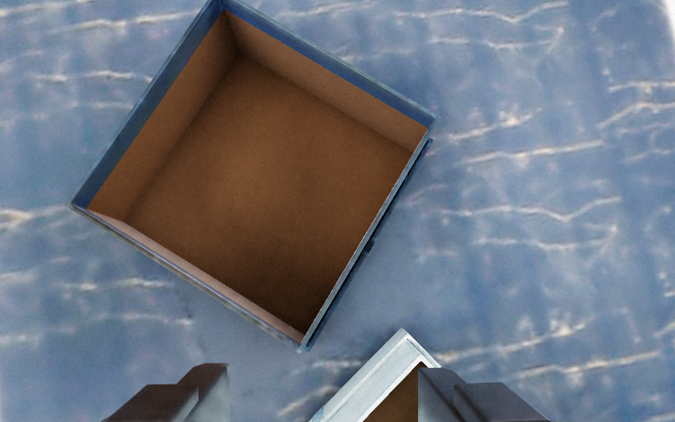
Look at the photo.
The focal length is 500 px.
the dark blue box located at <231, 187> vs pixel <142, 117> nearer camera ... pixel <142, 117>
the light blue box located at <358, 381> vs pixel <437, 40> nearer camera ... light blue box located at <358, 381>
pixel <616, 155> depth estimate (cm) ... 35
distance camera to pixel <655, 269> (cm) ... 35
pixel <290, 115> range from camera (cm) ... 34
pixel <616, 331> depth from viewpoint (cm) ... 34
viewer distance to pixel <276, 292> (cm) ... 32
